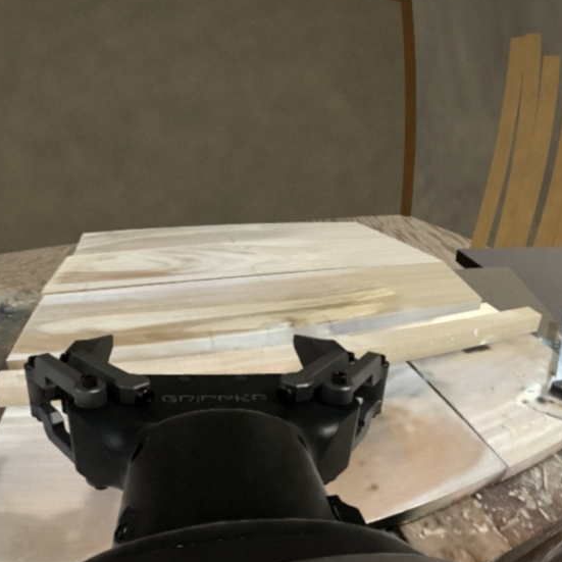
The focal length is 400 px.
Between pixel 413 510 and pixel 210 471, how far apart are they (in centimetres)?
32.0

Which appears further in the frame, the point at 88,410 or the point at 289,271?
the point at 289,271

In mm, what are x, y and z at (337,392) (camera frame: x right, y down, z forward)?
(18, 33, 119)

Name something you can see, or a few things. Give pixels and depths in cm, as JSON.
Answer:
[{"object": "pale board", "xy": [534, 426], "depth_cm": 39.2}, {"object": "long narrow pale wooden strip", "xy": [516, 325], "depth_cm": 57.9}]

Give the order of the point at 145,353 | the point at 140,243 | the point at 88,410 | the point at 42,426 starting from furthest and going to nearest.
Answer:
the point at 140,243
the point at 145,353
the point at 42,426
the point at 88,410

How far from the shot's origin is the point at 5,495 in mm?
261

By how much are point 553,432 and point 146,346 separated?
52.0 centimetres

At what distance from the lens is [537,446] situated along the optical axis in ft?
1.19

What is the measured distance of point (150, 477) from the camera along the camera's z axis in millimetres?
68

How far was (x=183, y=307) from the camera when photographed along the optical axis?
604 mm

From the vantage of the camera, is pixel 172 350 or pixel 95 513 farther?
pixel 172 350

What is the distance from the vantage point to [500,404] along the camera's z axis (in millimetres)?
433

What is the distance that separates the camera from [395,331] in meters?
0.53

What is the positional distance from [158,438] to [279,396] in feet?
0.15

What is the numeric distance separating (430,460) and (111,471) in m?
0.35

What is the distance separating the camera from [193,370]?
430 mm

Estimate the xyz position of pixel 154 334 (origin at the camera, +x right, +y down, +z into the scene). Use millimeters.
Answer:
(-170, 72, 520)

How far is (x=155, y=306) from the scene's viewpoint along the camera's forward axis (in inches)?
23.76
